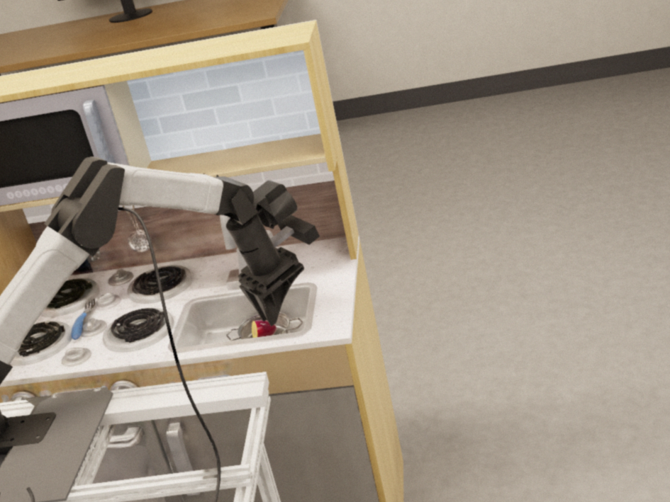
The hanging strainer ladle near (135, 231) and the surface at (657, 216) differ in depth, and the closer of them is the hanging strainer ladle near (135, 231).
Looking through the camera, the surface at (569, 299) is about 2.54 m away.
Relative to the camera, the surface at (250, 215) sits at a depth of 1.42 m.
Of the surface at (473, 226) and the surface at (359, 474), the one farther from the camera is the surface at (473, 226).
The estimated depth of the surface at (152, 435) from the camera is 1.58 m.
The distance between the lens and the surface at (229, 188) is 1.39 m.
